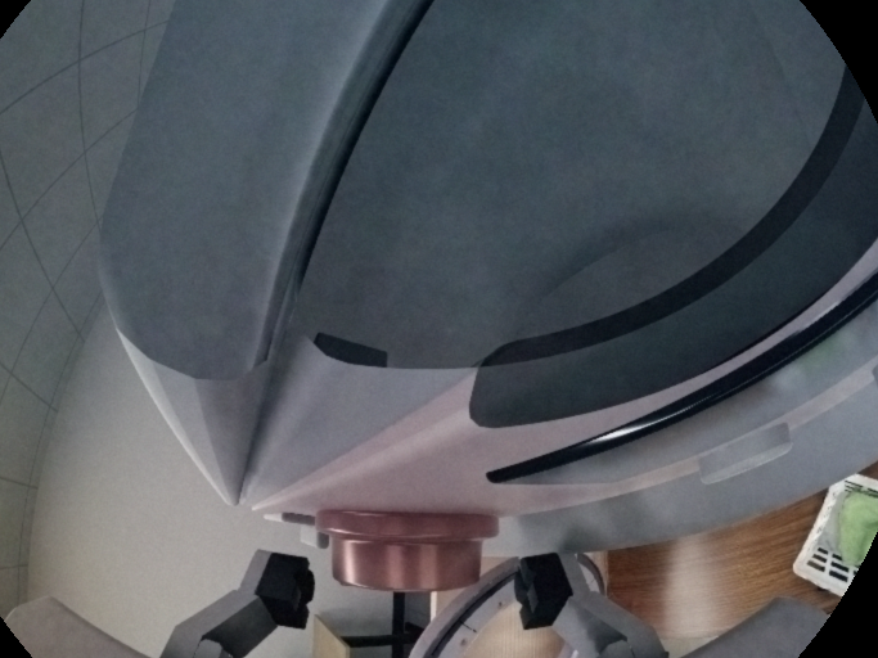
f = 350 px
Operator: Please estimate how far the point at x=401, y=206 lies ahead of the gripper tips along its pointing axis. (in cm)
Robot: Looks like 11.9 cm.
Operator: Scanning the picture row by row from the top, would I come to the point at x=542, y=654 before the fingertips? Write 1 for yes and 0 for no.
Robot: 0.
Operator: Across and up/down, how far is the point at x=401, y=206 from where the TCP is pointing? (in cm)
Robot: Shift it 0.7 cm left and 10.3 cm up.
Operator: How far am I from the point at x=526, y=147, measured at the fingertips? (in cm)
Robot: I'd put it at 16.9 cm.
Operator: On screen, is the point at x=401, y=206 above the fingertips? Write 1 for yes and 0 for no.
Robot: 1.
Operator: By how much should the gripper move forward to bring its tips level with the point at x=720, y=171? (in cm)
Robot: About 8.4 cm.
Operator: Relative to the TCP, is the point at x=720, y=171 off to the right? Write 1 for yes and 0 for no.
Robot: 1
